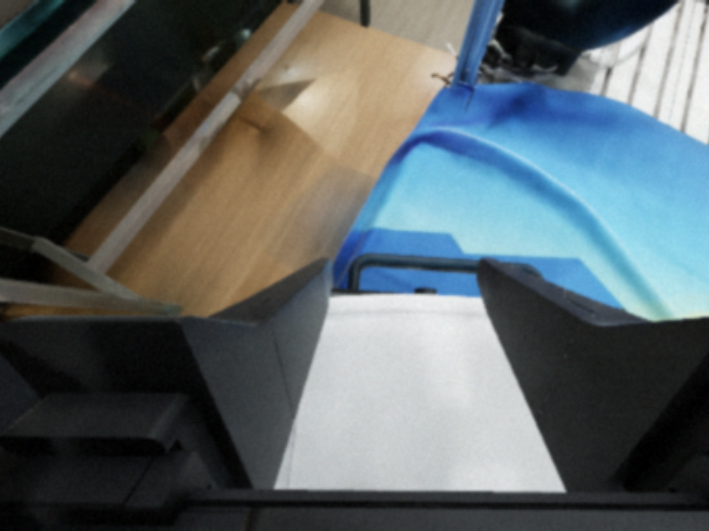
- From where this photo was taken, how far away is the spot at pixel (462,321)?
- About 12.8 cm
- From where this photo was taken, how far away is the spot at pixel (689,520)?
- About 2.5 cm
- From where this photo was taken, how far away is the spot at pixel (703,80)?
- About 37.2 cm
